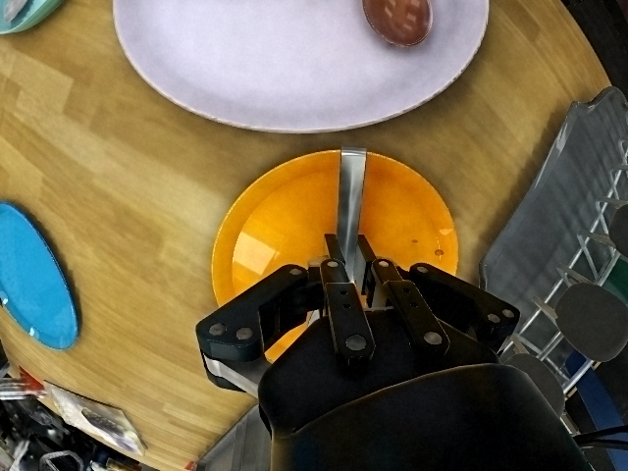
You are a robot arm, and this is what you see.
From where the picture was taken, the flat packet at x=65, y=402 is about 25.7 centimeters away.
In the comparison between the bright blue plate at x=46, y=295 and the silver spoon at x=350, y=169, the closer to the camera is the silver spoon.
Between the surface at x=407, y=29 and the surface at x=603, y=348, the one that comes first in depth is the surface at x=603, y=348.
Looking through the camera, the surface at x=257, y=18 is about 12.7 centimeters away.
The surface at x=276, y=285 is at a depth of 11.1 centimeters.
The distance separating the bright blue plate at x=46, y=295 and the flat packet at x=65, y=402 is roughly 25.7 centimeters.
Seen from the camera, the surface at x=443, y=399 lies at a depth of 3.7 centimeters.
